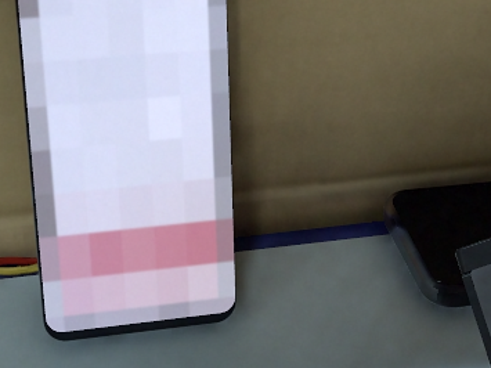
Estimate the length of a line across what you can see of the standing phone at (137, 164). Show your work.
True size ≈ 7.9 cm
Opposite edges: (29, 171), (232, 158)
Size in pixels = √((232 - 29)² + (171 - 158)²) = 203 px
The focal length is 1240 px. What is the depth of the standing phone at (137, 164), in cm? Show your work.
Distance = focal length · true size / size in pixels = 1240 · 7.9 / 203 = 48.3 cm
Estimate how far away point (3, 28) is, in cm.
47.7
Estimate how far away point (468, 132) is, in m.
0.57
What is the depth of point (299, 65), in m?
0.52
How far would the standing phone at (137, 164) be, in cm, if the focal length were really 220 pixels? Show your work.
Distance = focal length · true size / size in pixels = 220 · 7.9 / 203 = 8.6 cm
